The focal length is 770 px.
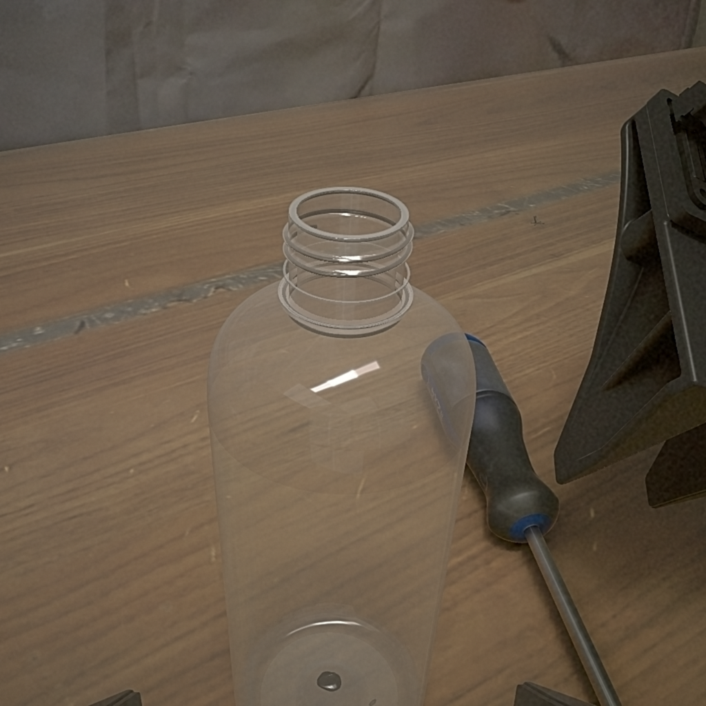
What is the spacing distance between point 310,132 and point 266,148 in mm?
56

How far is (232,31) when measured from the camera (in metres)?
0.661

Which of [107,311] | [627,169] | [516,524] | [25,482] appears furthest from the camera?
[107,311]

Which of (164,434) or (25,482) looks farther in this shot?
(164,434)

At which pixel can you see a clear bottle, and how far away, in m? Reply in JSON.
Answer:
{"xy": [378, 451], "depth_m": 0.153}

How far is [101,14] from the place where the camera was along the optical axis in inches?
23.45

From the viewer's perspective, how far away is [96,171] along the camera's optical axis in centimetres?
59.3

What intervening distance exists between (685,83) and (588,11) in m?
0.137

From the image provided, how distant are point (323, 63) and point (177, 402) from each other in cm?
46.7

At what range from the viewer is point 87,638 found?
0.267 metres

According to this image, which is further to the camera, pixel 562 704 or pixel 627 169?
pixel 627 169

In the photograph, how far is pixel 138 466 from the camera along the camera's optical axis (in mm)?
336

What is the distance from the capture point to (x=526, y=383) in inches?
15.57

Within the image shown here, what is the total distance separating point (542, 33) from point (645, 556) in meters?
0.702

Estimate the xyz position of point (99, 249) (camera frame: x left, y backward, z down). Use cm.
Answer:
(16.1, -49.3, -6.6)

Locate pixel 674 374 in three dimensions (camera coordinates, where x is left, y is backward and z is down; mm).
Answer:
(-94, -227, 6)

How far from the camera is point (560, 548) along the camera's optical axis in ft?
1.010

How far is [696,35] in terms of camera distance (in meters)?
1.098

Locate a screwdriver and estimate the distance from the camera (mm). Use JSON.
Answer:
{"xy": [500, 471], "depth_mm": 307}
